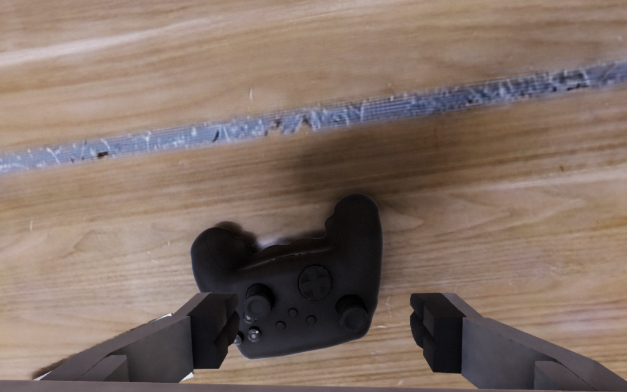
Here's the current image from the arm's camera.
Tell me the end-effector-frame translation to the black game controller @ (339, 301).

Right 1.2 cm, down 3.4 cm, forward 6.4 cm

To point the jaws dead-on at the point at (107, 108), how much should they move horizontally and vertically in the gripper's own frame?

Left 20.4 cm, up 11.9 cm

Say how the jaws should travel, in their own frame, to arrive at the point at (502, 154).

Right 15.2 cm, up 7.3 cm, forward 10.9 cm

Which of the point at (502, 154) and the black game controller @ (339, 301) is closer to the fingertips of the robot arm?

The black game controller @ (339, 301)

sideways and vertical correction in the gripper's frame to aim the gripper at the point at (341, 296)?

Right 1.3 cm, down 3.0 cm

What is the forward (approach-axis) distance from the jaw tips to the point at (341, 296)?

6.5 cm

